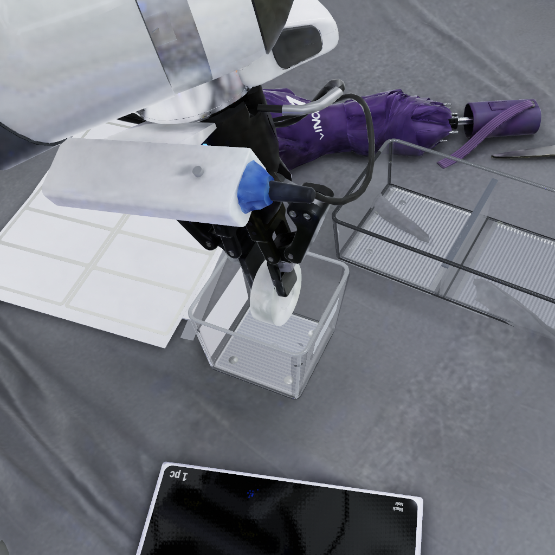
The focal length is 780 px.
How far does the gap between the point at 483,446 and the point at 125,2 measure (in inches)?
17.32

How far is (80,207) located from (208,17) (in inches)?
7.02

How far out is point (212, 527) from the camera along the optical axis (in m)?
0.547

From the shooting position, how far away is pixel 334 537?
53.9cm

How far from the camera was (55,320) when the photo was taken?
699mm

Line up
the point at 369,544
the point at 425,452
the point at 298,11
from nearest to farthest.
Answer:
the point at 298,11
the point at 369,544
the point at 425,452

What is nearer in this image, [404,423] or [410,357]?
[404,423]

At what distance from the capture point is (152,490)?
586mm

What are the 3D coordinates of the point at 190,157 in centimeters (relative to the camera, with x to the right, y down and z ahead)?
(-4.7, -6.5, 41.8)

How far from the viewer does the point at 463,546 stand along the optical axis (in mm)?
551

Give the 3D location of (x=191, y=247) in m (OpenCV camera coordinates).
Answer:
(-0.082, -0.029, 0.746)

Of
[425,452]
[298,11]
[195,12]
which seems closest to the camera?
[195,12]

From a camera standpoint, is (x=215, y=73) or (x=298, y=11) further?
(x=298, y=11)

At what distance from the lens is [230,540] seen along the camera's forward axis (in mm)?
541

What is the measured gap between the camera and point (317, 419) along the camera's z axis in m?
0.623

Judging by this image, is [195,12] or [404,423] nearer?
[195,12]

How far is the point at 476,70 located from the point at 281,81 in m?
0.234

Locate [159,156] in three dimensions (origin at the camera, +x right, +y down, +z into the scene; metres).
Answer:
(-0.065, -0.067, 0.427)

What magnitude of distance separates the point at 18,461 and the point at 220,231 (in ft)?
0.779

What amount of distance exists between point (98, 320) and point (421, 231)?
1.031ft

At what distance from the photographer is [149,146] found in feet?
1.422

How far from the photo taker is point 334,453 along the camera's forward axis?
0.601 metres

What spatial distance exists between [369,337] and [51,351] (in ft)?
0.908
